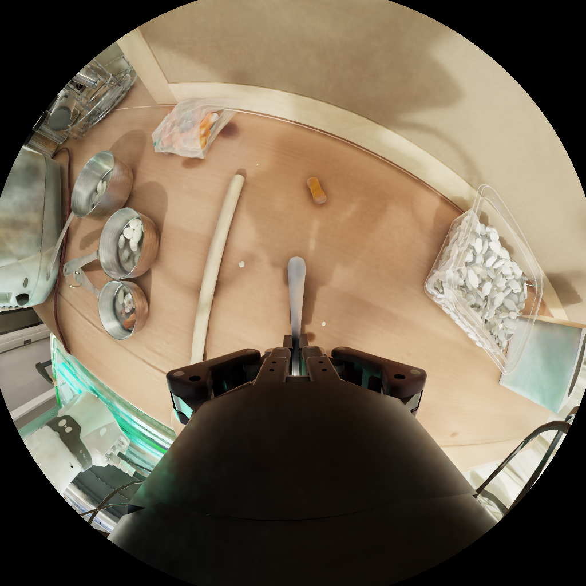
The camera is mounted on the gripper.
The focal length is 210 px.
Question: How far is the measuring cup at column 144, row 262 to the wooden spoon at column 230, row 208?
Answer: 98 mm

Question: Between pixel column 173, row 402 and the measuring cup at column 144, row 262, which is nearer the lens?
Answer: Pixel column 173, row 402

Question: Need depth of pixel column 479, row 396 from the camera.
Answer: 209 mm

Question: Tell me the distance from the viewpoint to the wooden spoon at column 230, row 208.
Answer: 176 mm

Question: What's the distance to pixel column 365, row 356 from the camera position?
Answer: 110 mm

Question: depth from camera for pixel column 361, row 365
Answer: 107 mm

